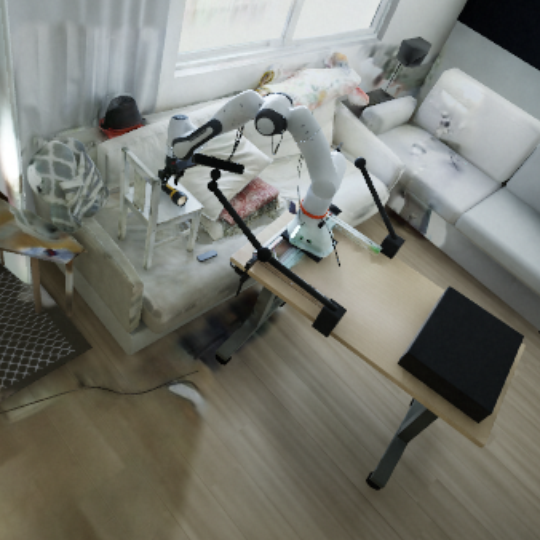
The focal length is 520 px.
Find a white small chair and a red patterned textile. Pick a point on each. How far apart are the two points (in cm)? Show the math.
White small chair: pixel (152, 198), depth ≈ 221.6 cm
Red patterned textile: pixel (243, 200), depth ≈ 284.6 cm
Difference across the image ≈ 39.7 cm
Depth difference = 284.6 - 221.6 = 63.0 cm
Total distance = √(difference across the image² + depth difference²) = √(39.7² + 63.0²) = 74.5 cm
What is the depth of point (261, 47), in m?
3.21
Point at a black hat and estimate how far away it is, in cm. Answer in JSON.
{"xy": [127, 115], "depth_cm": 254.6}
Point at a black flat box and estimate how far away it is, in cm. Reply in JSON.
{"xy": [484, 353], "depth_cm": 207.4}
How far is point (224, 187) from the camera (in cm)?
275.1
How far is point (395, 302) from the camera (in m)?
2.27
